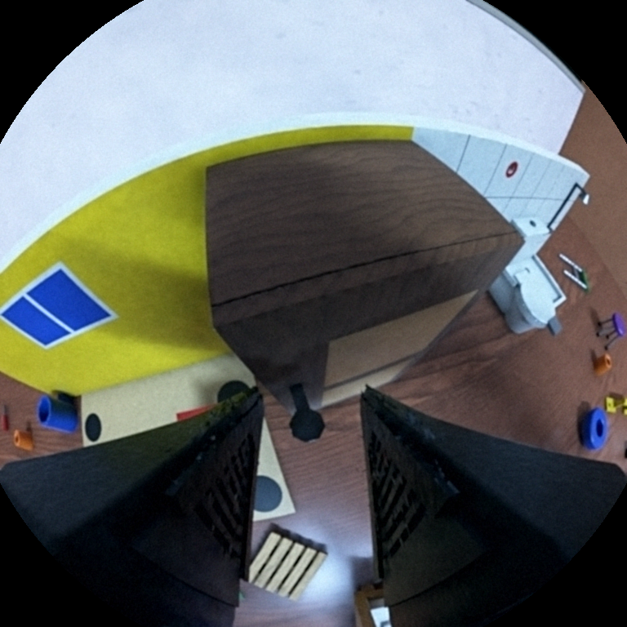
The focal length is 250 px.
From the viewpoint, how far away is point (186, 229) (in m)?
0.105

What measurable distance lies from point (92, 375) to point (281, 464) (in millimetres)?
214

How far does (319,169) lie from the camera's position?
0.249ft

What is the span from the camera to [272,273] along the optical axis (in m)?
0.053

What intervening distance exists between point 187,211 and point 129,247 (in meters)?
0.038

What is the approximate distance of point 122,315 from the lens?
5.27 inches

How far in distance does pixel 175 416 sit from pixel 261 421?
0.600 ft

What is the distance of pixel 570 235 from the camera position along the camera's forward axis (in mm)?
360

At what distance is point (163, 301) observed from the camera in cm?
14.0

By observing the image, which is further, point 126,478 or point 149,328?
point 149,328

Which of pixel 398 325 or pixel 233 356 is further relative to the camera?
pixel 233 356

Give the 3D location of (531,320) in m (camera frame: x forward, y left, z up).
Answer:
(0.199, -0.243, -0.008)

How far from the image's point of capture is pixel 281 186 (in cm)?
7.0

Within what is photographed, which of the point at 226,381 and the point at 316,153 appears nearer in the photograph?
the point at 316,153

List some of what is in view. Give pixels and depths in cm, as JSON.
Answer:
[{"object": "duckboard", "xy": [282, 589], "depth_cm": 11.3}, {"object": "toy room wall", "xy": [150, 280], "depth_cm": 12.1}]

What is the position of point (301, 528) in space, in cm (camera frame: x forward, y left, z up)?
(15.4, 1.0, -18.5)

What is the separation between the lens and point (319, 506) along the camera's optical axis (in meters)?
0.165

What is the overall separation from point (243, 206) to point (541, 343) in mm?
377
